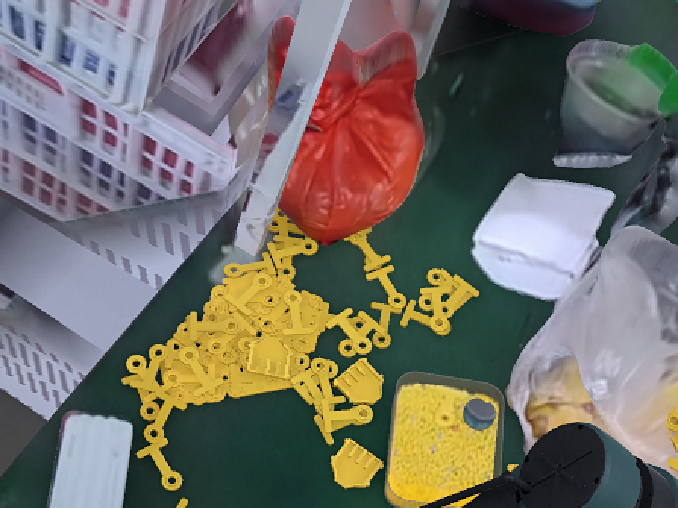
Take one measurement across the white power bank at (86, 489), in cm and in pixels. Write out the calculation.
Physical size ≈ 7.1 cm
Edges: (50, 484), (124, 495)
Size in the image = sqrt((124 - 50)^2 + (495 - 484)^2) = 75 px
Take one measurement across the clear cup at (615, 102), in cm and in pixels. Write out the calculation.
Physical size ≈ 14.9 cm
Edges: (608, 166), (623, 45)
Size in the image = sqrt((623 - 608)^2 + (166 - 45)^2) = 122 px
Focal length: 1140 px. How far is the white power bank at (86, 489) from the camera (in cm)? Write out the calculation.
Distance from the camera = focal length * physical size / size in the image = 1140 * 7.1 / 75 = 107.9 cm
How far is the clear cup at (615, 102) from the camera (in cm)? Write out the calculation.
Distance from the camera = focal length * physical size / size in the image = 1140 * 14.9 / 122 = 139.2 cm
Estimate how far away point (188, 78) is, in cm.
137.9
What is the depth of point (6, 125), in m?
1.471
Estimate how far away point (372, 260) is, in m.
1.277
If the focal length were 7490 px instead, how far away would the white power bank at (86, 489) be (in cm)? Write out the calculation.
Distance from the camera = focal length * physical size / size in the image = 7490 * 7.1 / 75 = 709.1 cm
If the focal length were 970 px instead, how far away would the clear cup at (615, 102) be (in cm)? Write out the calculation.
Distance from the camera = focal length * physical size / size in the image = 970 * 14.9 / 122 = 118.5 cm
